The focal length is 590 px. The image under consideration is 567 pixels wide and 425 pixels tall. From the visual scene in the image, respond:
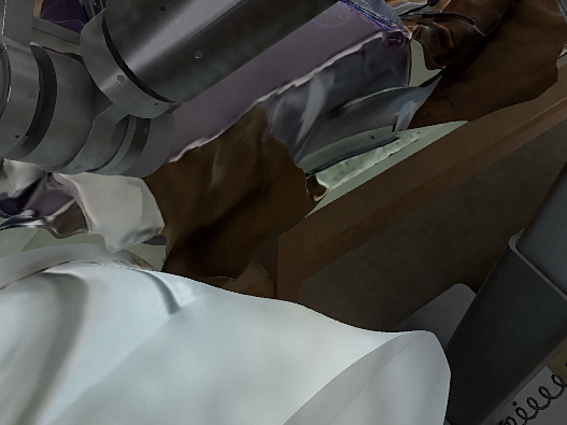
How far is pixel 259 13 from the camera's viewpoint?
0.312m

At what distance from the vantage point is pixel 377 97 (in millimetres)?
805

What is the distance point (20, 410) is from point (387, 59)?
2.002 ft

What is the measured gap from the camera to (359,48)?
0.791m

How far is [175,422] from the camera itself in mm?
532

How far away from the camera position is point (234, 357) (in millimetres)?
561

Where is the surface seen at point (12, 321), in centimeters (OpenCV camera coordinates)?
(-24.9, 9.9, 54.3)

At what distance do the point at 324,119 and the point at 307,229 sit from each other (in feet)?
2.357

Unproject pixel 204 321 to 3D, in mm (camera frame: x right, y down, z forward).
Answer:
(-75, 103, 564)

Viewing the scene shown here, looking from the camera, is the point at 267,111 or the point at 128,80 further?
the point at 267,111

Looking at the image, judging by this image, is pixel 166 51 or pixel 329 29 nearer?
pixel 166 51

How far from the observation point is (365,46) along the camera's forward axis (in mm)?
794

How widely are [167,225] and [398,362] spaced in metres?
0.315

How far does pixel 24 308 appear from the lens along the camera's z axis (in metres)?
0.550

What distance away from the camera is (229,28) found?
0.318 m

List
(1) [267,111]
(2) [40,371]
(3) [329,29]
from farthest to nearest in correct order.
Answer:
1. (3) [329,29]
2. (1) [267,111]
3. (2) [40,371]

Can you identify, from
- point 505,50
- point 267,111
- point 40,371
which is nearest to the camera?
point 40,371

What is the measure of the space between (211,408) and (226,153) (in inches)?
11.56

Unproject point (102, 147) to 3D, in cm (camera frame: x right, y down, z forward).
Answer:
(-12.5, -4.5, 40.3)

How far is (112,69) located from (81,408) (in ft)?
1.034

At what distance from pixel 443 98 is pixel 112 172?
62.4 cm

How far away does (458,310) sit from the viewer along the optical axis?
167.0 centimetres

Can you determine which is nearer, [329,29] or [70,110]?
[70,110]
